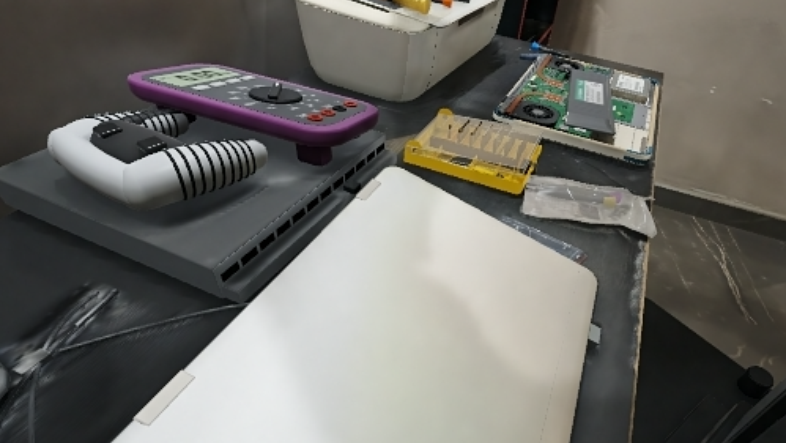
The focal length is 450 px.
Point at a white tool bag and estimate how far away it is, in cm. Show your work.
Position in the image: (563, 189)
Opposite edges: (524, 192), (652, 215)
Apparent size = sqrt((652 - 524)^2 + (215 - 192)^2) = 130 px
True size ≈ 14.8 cm
Distance from the camera = focal length * true size / apparent size = 450 * 14.8 / 130 = 51.2 cm
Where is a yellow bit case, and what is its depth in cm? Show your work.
Position in the image: (490, 141)
Opposite edges: (415, 137), (538, 164)
Apparent size = sqrt((538 - 415)^2 + (164 - 137)^2) = 126 px
True size ≈ 16.1 cm
Distance from the camera = focal length * true size / apparent size = 450 * 16.1 / 126 = 57.5 cm
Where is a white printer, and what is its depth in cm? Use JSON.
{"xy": [366, 57], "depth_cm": 64.5}
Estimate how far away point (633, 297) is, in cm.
43.6
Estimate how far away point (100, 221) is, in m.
0.377
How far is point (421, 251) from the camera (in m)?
0.369
